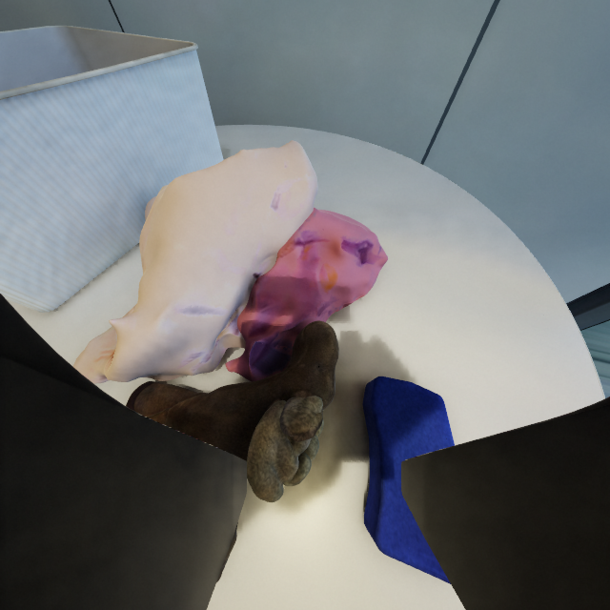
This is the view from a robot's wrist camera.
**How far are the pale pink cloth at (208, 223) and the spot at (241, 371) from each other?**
Around 12.4 cm

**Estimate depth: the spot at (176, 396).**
Around 17.2 cm

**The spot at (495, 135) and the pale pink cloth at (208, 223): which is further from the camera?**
The spot at (495, 135)

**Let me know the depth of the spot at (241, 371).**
Around 17.0 cm

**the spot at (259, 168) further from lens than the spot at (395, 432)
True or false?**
True

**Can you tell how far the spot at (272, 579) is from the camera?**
Around 13.7 cm

